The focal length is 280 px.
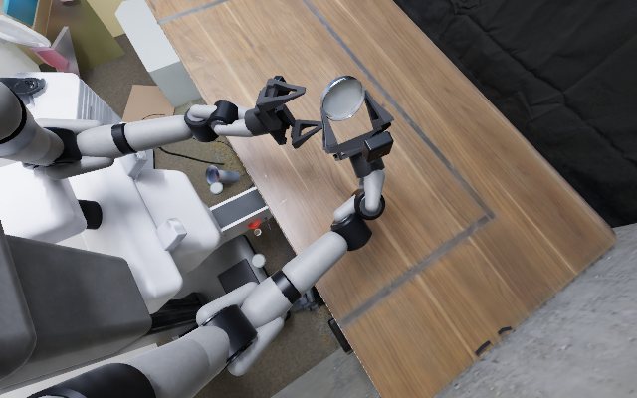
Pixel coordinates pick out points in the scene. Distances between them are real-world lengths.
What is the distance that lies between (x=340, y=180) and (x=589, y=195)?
75.6 cm

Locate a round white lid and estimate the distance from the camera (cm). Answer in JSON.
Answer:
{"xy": [347, 95], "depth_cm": 51.0}

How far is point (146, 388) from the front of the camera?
0.239 meters

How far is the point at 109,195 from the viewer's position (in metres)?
0.681

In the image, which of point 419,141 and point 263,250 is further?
point 263,250

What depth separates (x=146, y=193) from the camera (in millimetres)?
783

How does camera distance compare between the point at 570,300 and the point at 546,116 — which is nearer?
the point at 570,300

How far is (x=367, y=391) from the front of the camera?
783mm

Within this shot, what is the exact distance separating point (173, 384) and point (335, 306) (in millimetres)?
403

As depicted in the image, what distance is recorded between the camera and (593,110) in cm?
72.8

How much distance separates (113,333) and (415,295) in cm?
58.6

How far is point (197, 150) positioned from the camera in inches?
66.97

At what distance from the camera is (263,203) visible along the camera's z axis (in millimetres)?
1209

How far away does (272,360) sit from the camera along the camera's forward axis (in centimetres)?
135.0

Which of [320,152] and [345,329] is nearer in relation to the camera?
[345,329]

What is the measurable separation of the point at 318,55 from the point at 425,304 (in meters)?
0.777

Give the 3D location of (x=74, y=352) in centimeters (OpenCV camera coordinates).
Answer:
(-32.1, 20.2, 36.3)

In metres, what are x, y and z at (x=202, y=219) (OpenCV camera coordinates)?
(-0.369, 0.065, 0.878)
